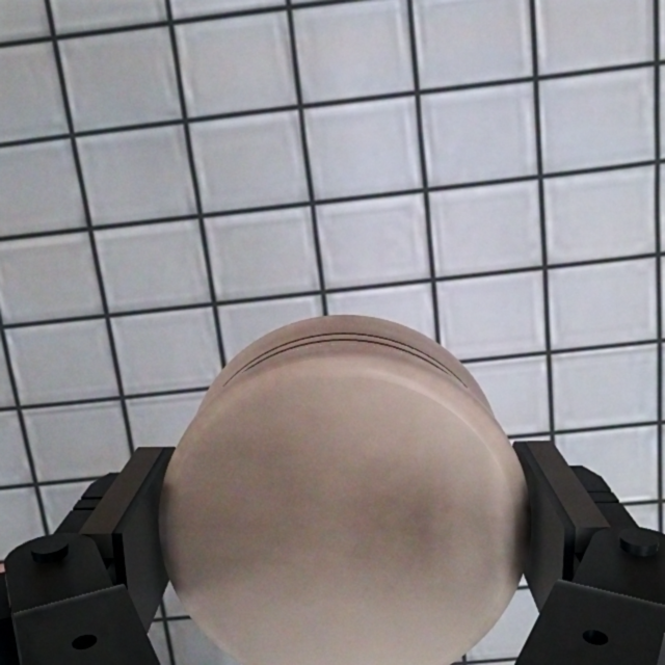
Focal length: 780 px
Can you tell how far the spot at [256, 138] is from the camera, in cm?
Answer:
32.1
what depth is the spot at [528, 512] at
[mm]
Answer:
133
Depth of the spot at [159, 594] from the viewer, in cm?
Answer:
13.5
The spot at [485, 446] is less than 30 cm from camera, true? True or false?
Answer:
true
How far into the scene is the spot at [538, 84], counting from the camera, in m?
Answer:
0.314
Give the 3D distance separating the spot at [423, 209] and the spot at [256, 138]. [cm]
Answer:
7.5
